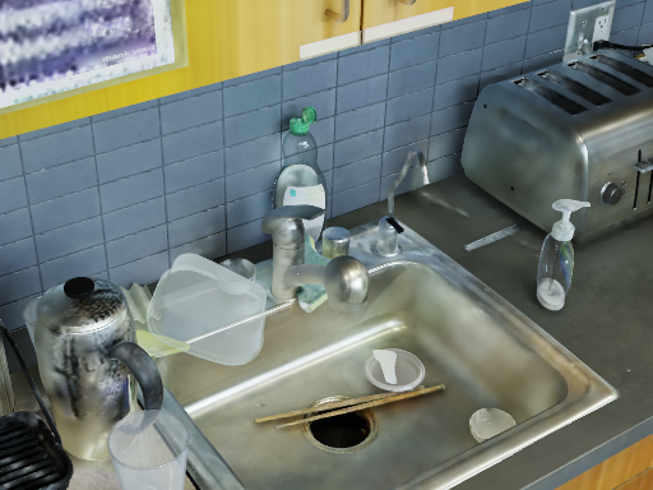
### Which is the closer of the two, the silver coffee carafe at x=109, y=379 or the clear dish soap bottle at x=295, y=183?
the silver coffee carafe

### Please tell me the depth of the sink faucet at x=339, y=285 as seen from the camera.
around 1.27 meters

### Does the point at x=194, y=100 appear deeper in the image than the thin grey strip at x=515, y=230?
no

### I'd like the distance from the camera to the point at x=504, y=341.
around 1.49 meters

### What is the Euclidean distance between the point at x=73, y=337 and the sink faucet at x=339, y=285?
around 0.32 meters

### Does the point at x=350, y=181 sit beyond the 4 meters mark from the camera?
no

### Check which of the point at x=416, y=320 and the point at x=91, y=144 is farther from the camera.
the point at x=416, y=320

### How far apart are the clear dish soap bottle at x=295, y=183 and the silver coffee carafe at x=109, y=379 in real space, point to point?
around 0.49 meters

